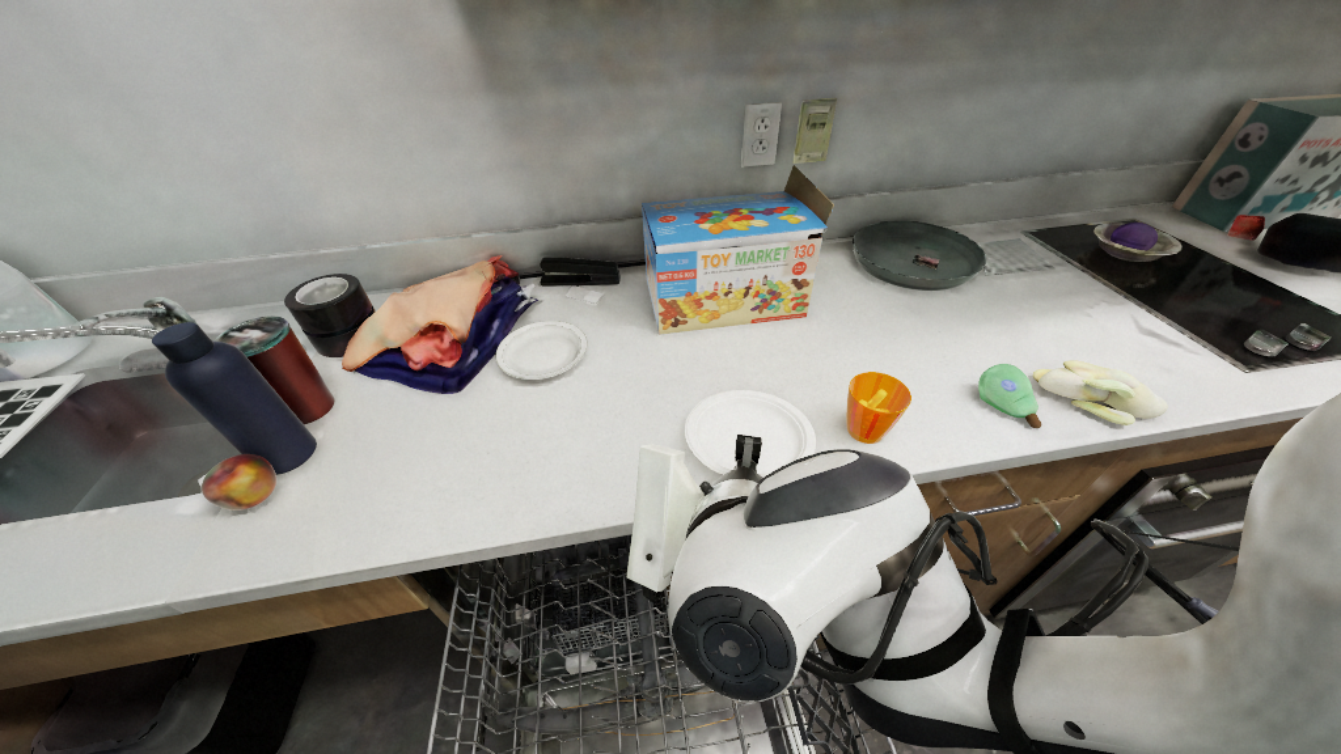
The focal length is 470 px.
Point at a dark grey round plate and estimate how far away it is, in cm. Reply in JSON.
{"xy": [963, 261], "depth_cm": 100.1}
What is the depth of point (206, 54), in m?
0.703
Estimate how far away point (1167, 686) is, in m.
0.201
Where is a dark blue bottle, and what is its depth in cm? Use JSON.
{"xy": [223, 375], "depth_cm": 54.2}
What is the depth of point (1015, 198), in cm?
110.3
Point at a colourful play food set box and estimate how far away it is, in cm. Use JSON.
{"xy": [692, 248], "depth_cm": 74.7}
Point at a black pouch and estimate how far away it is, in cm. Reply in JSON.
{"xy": [1314, 246], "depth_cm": 91.6}
